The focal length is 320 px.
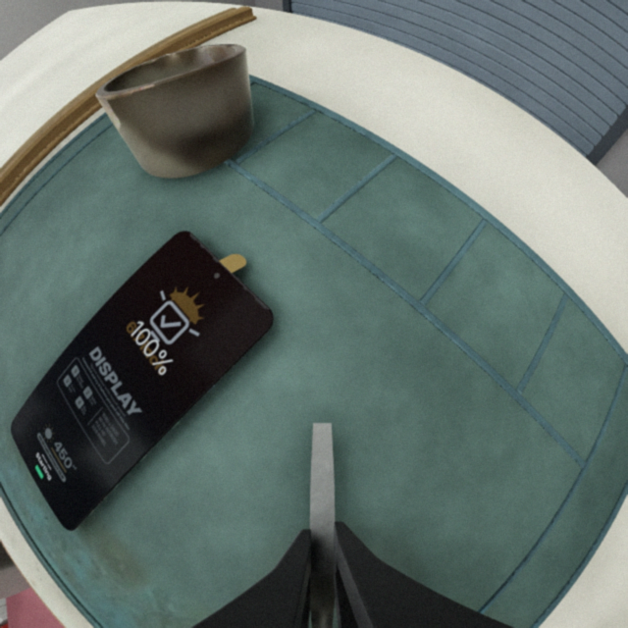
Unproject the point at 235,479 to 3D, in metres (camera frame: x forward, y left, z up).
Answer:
(0.125, 0.034, -0.072)

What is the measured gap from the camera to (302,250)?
158 mm

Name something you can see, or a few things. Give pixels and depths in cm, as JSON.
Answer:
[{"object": "grey-beige tapered cylinder", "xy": [203, 93], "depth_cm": 12.9}]

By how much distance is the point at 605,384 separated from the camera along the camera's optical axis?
5.21 inches

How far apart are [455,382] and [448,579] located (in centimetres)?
9.9

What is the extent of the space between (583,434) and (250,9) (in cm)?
49.6

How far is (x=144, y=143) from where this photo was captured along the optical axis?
0.15 m

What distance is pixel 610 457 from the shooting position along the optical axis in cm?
11.8

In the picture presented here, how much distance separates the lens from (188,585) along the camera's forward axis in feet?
0.35

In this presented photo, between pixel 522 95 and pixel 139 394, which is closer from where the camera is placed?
pixel 139 394

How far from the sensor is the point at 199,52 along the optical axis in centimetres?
15.8

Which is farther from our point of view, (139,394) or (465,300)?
(465,300)

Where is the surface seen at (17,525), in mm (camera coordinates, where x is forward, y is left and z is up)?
(105, 183, -131)

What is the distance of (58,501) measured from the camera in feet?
0.36

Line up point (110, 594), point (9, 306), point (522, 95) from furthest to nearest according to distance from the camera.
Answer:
1. point (522, 95)
2. point (9, 306)
3. point (110, 594)

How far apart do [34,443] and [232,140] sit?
0.680 feet

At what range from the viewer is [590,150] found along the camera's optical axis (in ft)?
3.35

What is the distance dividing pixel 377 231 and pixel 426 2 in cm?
179.5
